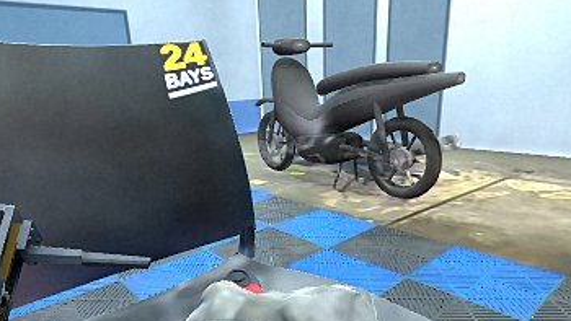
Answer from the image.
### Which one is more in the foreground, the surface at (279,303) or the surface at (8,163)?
surface at (279,303)

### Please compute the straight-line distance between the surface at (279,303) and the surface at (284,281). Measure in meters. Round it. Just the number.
0.15

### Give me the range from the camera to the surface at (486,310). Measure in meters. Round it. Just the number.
1.21

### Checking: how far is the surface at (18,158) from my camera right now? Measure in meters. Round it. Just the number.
0.50

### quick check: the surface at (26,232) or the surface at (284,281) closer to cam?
surface at (26,232)

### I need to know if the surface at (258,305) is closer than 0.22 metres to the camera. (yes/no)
No.

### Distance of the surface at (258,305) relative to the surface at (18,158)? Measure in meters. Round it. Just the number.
0.37

